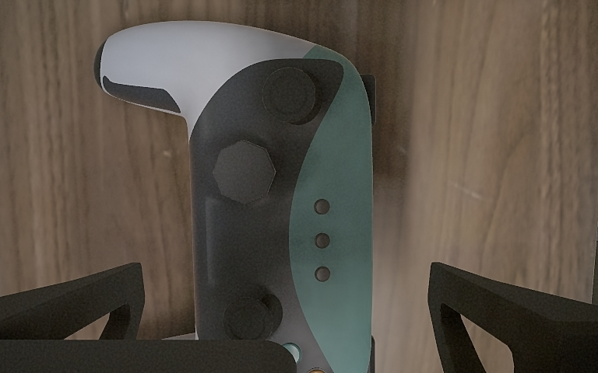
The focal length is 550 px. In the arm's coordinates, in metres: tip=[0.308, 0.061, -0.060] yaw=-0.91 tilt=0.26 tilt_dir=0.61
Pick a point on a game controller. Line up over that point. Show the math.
Game controller: pixel (293, 102)
Spot straight below the gripper: (286, 264)
Offset right in the image: about 0.002 m
Offset up in the image: about 0.056 m
Image right, in the arm's axes = (cos(yaw), sin(yaw)) = (cos(-0.91), sin(-0.91)) = (0.614, -0.790)
Image up, in the arm's axes = (-sin(yaw), cos(yaw)) = (0.790, 0.614)
Move = offset right * image right + offset up * image up = 0.002 * (0.614, -0.790) + 0.056 * (0.790, 0.614) = (0.045, 0.033) m
New position = tip + move = (0.308, 0.061) + (0.045, 0.033) = (0.353, 0.094) m
Distance to move = sqrt(0.045^2 + 0.033^2) = 0.056 m
Already lined up (within 0.02 m)? 0.056 >= 0.02, so no
